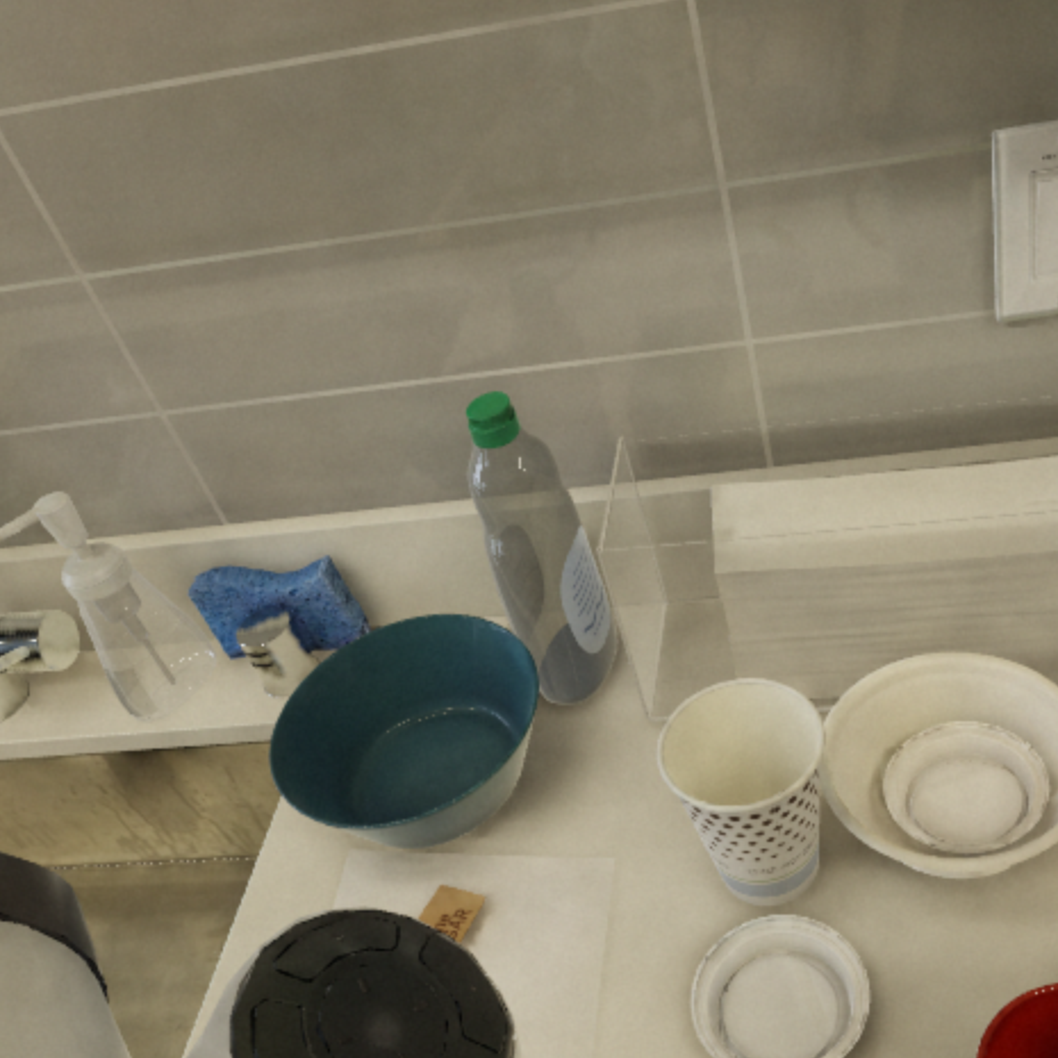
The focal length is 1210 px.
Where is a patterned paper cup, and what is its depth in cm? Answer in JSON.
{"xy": [751, 765], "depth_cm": 70.5}
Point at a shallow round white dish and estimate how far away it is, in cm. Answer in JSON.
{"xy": [756, 1006], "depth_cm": 64.5}
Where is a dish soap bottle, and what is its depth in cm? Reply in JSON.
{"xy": [542, 597], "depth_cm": 76.0}
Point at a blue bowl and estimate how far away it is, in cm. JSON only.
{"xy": [406, 756], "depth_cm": 82.5}
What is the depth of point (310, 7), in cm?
63.2
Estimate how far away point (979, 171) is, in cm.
66.9
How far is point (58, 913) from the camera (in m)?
0.333
